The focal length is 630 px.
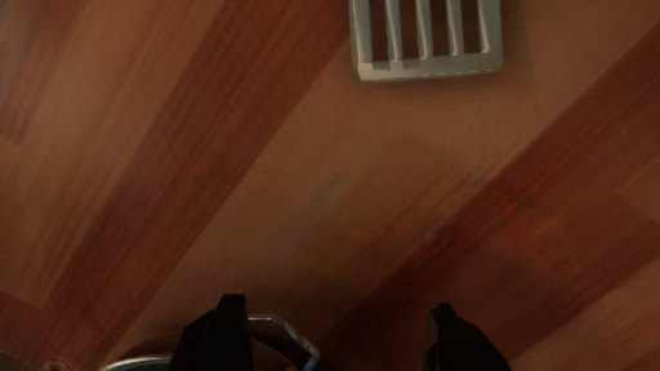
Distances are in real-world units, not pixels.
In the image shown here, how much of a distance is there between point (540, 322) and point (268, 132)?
0.370 ft

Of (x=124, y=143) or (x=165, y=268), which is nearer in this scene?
(x=124, y=143)

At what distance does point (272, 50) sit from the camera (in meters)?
0.17

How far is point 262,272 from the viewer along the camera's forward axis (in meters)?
0.21

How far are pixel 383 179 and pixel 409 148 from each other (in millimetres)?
13

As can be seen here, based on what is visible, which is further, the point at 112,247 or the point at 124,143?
the point at 112,247

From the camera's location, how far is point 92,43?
16.9cm

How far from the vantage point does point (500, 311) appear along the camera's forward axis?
0.21 metres

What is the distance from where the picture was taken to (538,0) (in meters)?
0.15

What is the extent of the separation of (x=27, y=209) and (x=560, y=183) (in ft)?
0.55

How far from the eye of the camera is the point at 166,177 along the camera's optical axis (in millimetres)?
193

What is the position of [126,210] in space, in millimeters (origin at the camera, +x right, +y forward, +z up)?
(-65, 202, -8)

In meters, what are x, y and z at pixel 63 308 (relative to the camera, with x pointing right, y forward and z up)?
(-0.098, 0.233, -0.045)

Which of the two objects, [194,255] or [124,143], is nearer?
[124,143]

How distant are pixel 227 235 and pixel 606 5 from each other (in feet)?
0.42

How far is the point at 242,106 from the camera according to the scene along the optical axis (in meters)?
0.18

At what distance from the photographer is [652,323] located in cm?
20.9

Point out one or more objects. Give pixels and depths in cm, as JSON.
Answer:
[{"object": "slotted spatula", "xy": [420, 70], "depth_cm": 14.5}]
